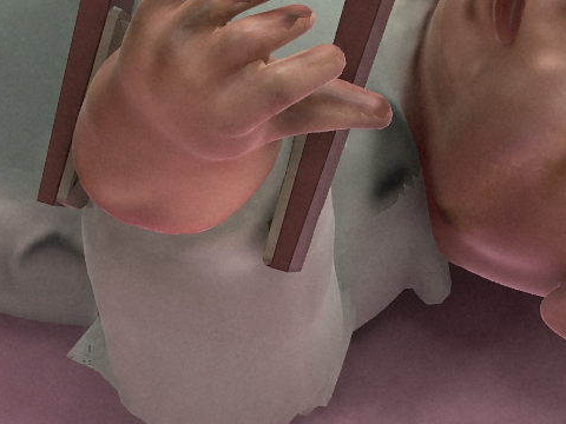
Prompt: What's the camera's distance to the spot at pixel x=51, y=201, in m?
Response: 0.524

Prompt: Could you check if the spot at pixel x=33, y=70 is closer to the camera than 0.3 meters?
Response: No.

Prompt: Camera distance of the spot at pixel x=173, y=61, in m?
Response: 0.468

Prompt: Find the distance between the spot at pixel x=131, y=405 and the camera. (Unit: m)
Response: 0.617

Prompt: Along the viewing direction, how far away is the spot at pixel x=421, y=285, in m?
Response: 0.671

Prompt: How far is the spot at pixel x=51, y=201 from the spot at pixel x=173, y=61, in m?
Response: 0.067

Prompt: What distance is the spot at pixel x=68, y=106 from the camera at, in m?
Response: 0.524

